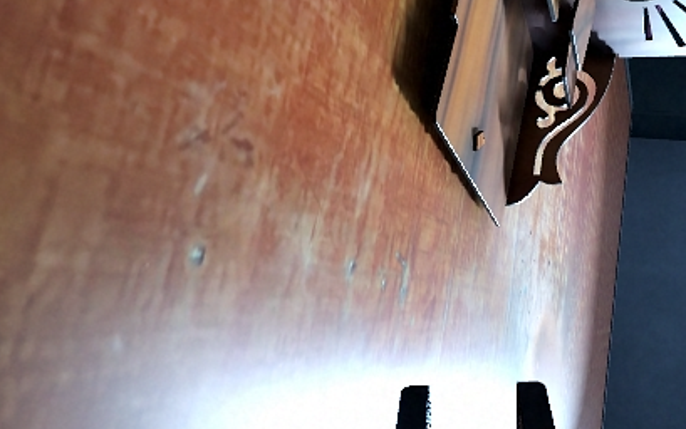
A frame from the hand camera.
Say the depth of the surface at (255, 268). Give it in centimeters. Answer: 22.9 cm
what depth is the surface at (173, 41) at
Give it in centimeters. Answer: 18.2 cm
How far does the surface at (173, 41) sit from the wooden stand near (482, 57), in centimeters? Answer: 24.5 cm
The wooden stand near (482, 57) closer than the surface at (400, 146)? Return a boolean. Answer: False
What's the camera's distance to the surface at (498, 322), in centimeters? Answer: 55.0 cm
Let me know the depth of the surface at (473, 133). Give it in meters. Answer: 0.380 m
